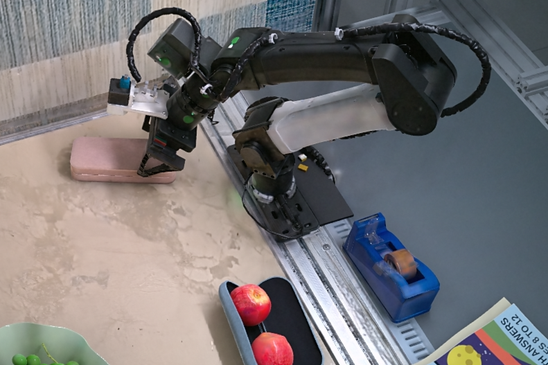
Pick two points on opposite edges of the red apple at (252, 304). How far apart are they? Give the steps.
Real span ≈ 5.4 cm
Edges: (244, 285), (261, 322)
Span in pixels = √((261 - 244)² + (322 - 285)²) = 41 px
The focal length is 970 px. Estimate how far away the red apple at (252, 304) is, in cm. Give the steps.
Distance = focal length · real span / span in pixels = 970 · 5.4 / 41 = 127.8 cm
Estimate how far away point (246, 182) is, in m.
1.440
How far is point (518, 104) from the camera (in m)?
1.610
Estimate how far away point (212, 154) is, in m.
1.554
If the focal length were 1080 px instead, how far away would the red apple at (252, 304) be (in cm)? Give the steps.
Distance = focal length · real span / span in pixels = 1080 · 5.4 / 41 = 142.2 cm
